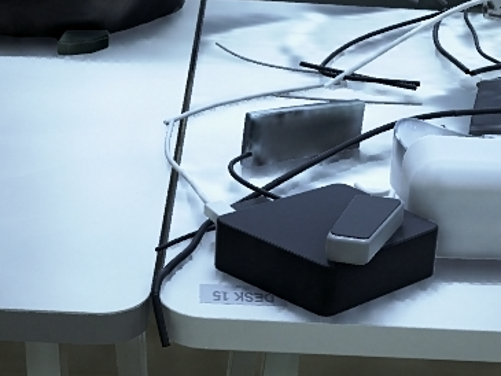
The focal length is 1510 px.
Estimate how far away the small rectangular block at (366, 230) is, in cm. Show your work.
Actual size ≈ 3.5 cm
Endpoints: (343, 214), (384, 243)
Size in pixels = √((384 − 343)² + (243 − 214)²) = 50 px
Depth = focal length × actual size ÷ size in pixels = 1510 × 3.5 ÷ 50 = 105.7 cm
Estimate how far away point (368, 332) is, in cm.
103.7
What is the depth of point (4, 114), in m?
1.350
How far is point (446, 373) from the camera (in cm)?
239.9
